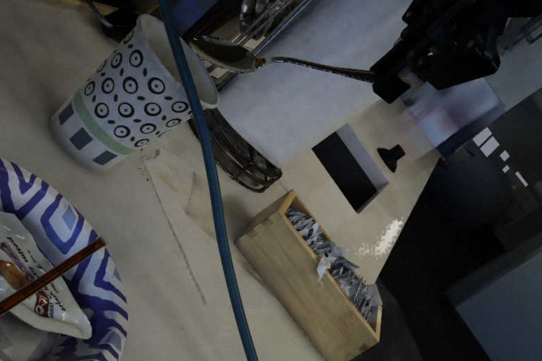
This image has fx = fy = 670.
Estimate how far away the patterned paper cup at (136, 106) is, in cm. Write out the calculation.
Real size ≈ 7.0 cm
Edge pixels: (94, 70), (166, 132)
Size in pixels = √((166 − 94)² + (132 − 70)²) = 95 px
Distance from the camera = focal length × real size ÷ size in pixels = 670 × 7.0 ÷ 95 = 49.4 cm
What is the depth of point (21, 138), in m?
0.481
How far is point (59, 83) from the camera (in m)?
0.576
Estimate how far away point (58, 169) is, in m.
0.497
